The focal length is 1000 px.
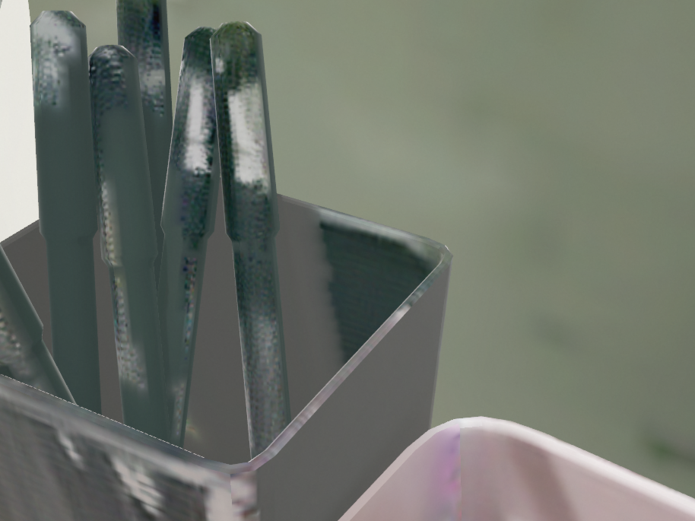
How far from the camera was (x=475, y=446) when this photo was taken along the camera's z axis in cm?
22.0

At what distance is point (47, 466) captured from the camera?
0.183 metres

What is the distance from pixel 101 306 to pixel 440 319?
0.085 m

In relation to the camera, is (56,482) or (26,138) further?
(26,138)

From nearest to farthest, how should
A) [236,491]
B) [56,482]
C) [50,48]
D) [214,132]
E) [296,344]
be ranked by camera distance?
[236,491]
[56,482]
[50,48]
[214,132]
[296,344]

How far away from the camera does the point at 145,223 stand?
0.218 meters

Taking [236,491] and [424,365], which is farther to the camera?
[424,365]

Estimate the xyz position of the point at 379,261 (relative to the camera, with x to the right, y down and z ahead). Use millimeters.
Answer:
(7, 0, 223)

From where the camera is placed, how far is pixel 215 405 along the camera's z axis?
0.273m

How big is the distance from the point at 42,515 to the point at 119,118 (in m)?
0.083

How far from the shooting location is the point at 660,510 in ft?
0.668

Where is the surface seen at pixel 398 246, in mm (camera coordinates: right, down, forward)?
(11, -3, 218)

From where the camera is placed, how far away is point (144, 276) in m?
0.218

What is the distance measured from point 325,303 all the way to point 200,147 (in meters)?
0.046

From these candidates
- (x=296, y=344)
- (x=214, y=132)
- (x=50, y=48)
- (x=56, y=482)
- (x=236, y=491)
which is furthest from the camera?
(x=296, y=344)

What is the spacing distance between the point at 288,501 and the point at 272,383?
54 mm

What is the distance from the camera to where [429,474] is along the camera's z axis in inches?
8.47

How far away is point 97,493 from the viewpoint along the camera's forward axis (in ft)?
0.587

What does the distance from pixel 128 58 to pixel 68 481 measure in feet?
0.297

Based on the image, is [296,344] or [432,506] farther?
[296,344]

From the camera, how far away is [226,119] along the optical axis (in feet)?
0.716

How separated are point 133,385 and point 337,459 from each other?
5.5cm

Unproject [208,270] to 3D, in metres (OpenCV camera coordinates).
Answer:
(-0.035, 0.002, 0.251)
